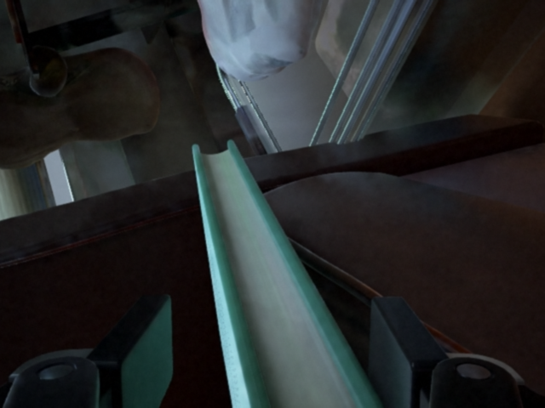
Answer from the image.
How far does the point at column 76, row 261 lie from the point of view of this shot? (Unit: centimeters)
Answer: roughly 37.4 centimeters
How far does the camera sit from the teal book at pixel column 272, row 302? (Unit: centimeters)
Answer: roughly 14.6 centimeters
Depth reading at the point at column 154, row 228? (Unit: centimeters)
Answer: roughly 39.3 centimeters
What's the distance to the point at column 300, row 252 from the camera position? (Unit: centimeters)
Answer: roughly 27.0 centimeters
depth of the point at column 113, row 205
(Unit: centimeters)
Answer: roughly 42.9 centimeters
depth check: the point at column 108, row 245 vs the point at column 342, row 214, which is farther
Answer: the point at column 108, row 245
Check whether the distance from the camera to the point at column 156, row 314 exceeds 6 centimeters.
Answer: yes
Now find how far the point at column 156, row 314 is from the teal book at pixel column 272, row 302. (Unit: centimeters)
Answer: roughly 4.9 centimeters
